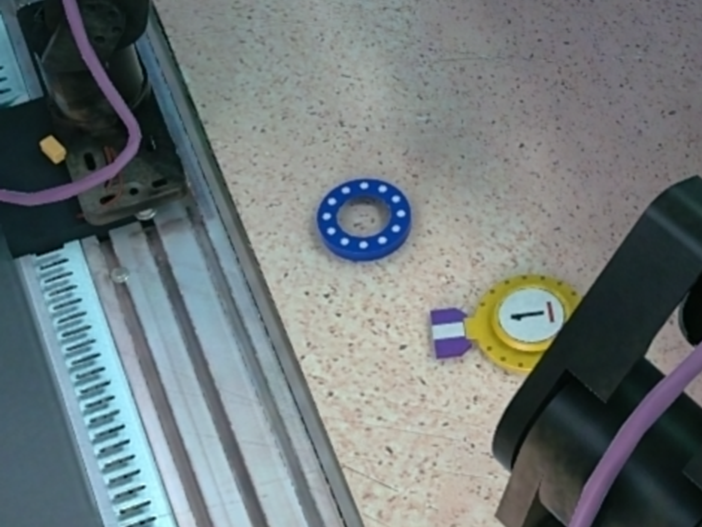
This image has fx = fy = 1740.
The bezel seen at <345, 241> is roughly 6 cm across.
